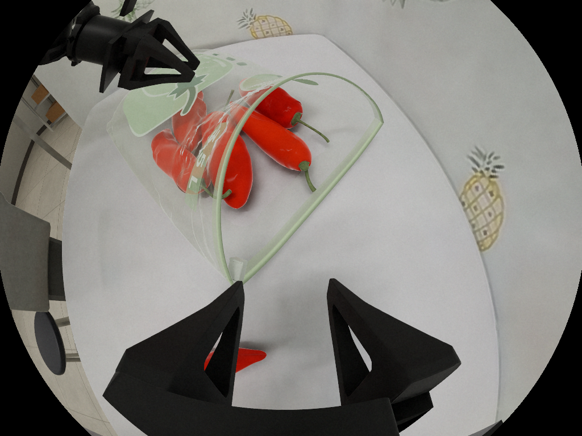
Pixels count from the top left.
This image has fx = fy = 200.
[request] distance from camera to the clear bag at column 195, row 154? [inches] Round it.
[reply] roughly 5 in
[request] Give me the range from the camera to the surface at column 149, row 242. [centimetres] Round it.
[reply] roughly 19 cm
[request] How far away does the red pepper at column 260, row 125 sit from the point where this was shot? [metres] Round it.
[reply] roughly 0.19 m
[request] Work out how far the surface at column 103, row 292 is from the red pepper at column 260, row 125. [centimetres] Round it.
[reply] roughly 28 cm
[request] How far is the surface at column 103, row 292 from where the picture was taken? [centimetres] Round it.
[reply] roughly 16 cm
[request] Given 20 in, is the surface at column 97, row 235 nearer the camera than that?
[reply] yes
